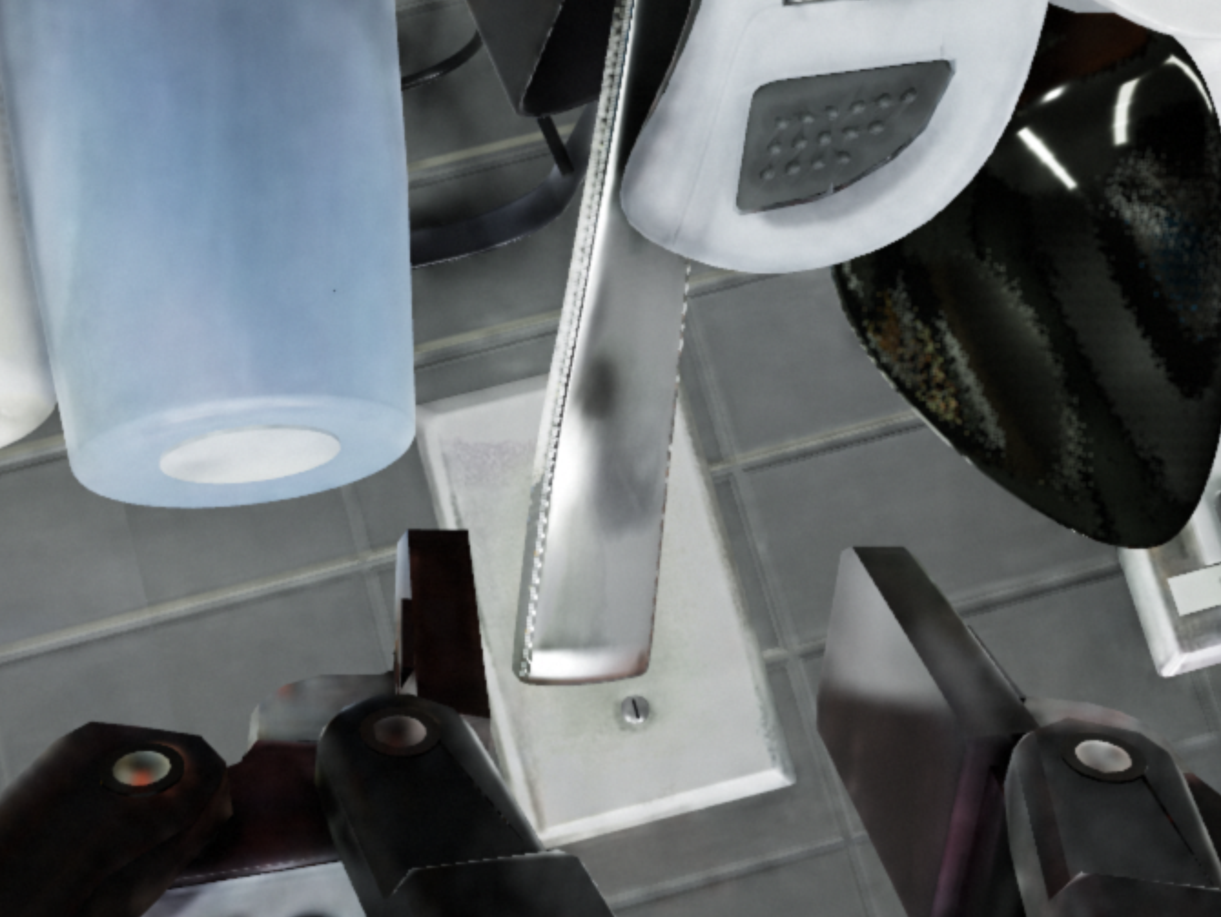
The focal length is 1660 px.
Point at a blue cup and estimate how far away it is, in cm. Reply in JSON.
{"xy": [146, 155], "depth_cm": 31.7}
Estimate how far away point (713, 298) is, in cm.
42.8
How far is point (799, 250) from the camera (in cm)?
16.4
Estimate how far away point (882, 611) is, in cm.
15.3
